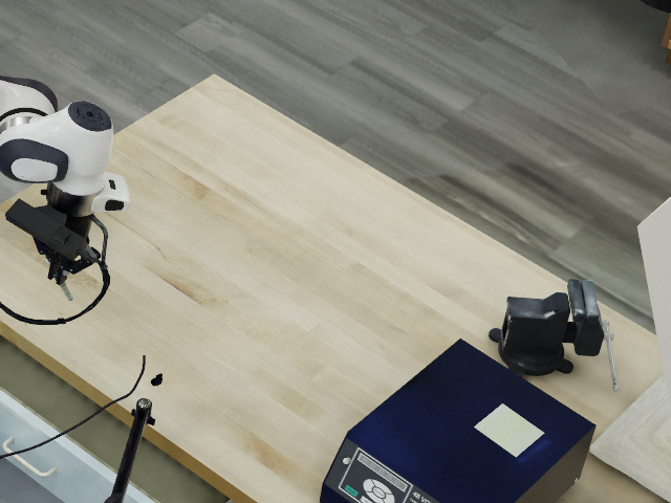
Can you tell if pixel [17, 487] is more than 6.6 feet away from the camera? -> yes
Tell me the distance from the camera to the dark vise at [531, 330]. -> ~10.6 feet
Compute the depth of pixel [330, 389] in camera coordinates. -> ~10.4 feet
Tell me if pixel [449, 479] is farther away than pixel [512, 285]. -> no
